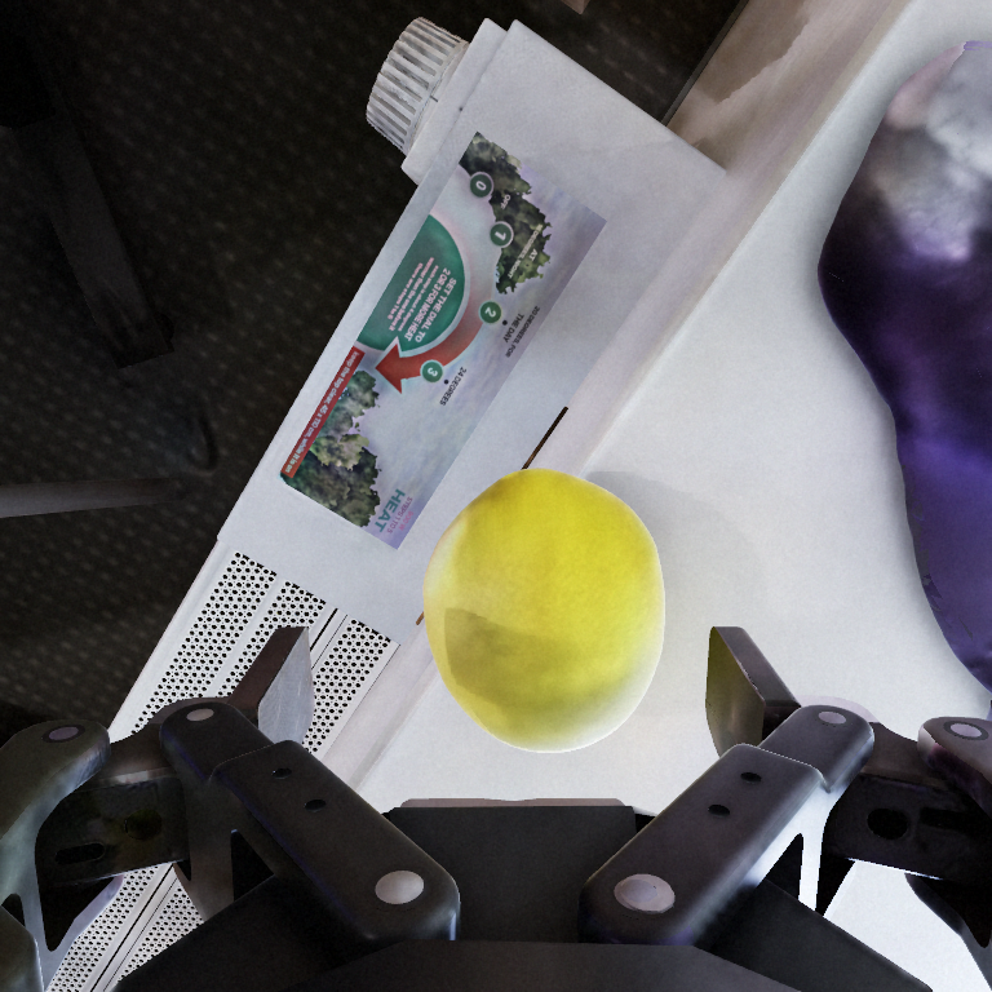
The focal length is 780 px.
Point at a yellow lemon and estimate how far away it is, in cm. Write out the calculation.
Location: (537, 677)
Edge pixels: (543, 467), (543, 753)
Apparent size = 753 − 467 = 286 px
Real size ≈ 7.6 cm
Depth = focal length × real size / apparent size = 780 × 7.6 / 286 = 20.7 cm
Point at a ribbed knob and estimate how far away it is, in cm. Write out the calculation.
Location: (389, 101)
Edge pixels: (382, 68), (430, 95)
Apparent size = √((430 − 382)² + (95 − 68)²) = 55 px
Real size ≈ 2.7 cm
Depth = focal length × real size / apparent size = 780 × 2.7 / 55 = 38.3 cm
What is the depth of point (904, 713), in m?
0.264
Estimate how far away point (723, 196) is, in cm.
35.0
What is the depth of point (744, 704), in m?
0.139
